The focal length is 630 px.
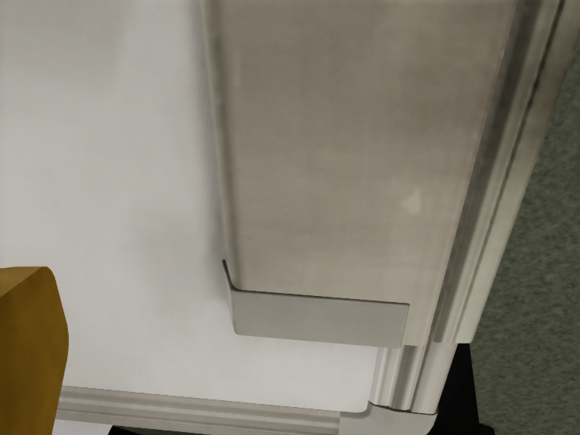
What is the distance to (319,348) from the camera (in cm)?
15.0

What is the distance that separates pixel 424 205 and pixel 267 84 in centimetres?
3.3

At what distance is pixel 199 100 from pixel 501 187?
0.167ft

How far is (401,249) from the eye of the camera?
112mm

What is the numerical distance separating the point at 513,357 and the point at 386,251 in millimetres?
1158

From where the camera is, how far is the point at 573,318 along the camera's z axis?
1.072 meters

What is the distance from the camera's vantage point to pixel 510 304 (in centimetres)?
106.4

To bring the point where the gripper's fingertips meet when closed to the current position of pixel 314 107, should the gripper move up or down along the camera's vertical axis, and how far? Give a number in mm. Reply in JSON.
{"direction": "up", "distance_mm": 26}

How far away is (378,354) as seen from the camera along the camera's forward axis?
0.487 ft

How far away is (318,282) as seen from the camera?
12.0 cm

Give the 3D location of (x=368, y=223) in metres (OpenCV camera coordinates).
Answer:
(0.014, 0.001, 0.108)

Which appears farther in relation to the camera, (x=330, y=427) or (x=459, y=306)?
(x=330, y=427)

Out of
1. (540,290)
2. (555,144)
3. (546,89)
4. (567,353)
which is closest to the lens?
(546,89)

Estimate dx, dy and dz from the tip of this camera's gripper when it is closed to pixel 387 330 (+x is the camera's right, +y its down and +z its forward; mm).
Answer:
(9, 13, 45)

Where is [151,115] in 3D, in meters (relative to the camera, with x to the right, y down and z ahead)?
(-0.023, -0.017, 0.106)

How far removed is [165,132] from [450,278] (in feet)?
0.192

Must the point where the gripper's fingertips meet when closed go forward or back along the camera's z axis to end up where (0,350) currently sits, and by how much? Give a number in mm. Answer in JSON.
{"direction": "back", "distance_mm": 18}

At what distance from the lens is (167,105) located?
105 mm

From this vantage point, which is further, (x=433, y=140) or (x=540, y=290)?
(x=540, y=290)

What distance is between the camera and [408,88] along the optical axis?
8.9 centimetres

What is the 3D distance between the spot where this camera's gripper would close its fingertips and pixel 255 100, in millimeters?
33

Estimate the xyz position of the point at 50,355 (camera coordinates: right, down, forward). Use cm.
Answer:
(-3.0, 1.8, 8.0)

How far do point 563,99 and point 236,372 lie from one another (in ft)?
2.417

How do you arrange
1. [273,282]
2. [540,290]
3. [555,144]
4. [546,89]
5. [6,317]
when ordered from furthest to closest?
[540,290] > [555,144] > [273,282] > [546,89] > [6,317]

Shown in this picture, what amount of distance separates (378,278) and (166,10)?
0.197ft

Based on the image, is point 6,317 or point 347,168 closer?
point 6,317

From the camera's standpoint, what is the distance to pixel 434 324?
0.130m
